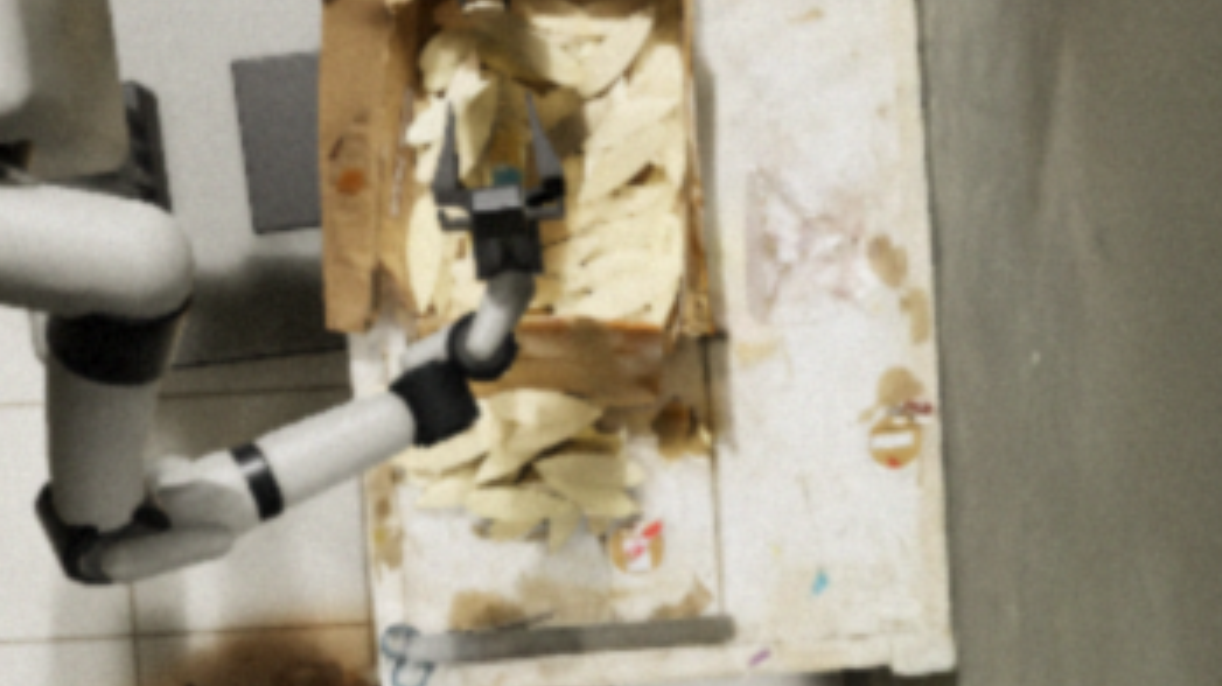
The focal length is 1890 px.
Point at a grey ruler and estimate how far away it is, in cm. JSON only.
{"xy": [684, 635], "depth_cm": 184.1}
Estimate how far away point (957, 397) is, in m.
1.777
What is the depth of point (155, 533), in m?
1.434
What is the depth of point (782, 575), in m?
1.836
